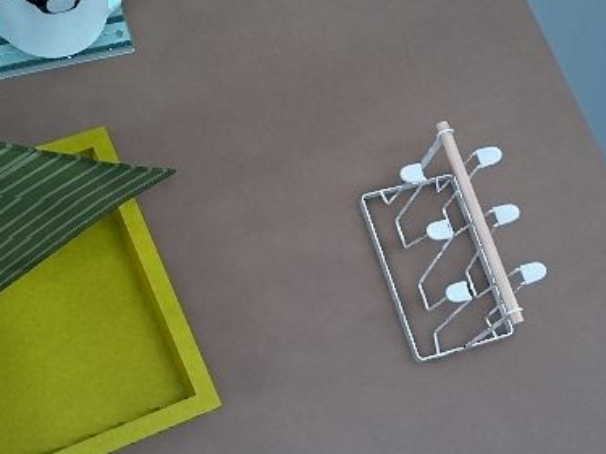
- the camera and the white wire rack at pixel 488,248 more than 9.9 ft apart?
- nope
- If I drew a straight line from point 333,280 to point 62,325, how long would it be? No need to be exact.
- A straight line from point 333,280 to point 62,325 would be 1 ft long.
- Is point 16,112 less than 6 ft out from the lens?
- yep
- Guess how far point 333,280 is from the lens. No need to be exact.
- The distance from the camera to point 333,280 is 4 ft.
